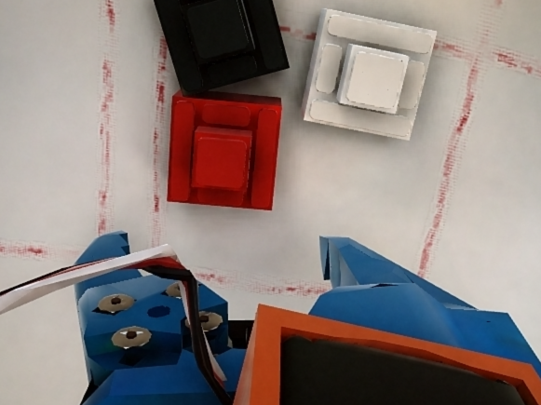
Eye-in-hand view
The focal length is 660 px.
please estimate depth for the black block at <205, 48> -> 17.6 centimetres
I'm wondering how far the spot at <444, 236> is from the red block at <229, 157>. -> 8.4 centimetres
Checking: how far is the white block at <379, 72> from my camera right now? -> 17.8 centimetres
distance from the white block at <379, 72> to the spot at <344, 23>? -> 1.8 centimetres
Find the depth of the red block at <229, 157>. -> 18.4 centimetres
